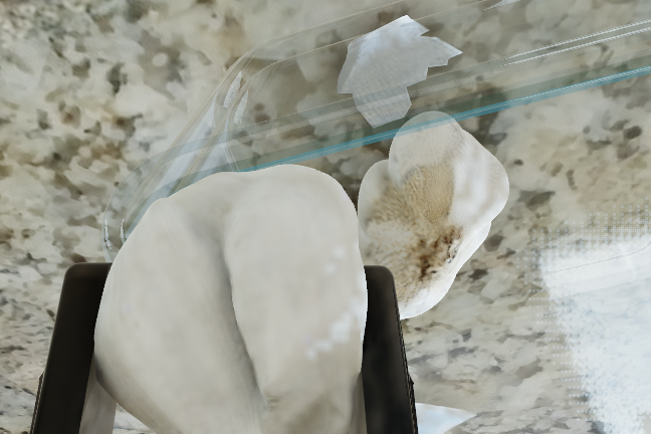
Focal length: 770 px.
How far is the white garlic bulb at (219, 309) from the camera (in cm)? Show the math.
True size ≈ 3.8 cm
Edges: (107, 275), (362, 353)
Size in pixels = √((362 − 107)² + (353 − 275)²) = 267 px
Depth = focal length × true size ÷ size in pixels = 770 × 3.8 ÷ 267 = 11.0 cm
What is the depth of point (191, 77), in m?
0.195
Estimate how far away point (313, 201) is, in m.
0.112
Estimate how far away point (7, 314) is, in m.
0.262
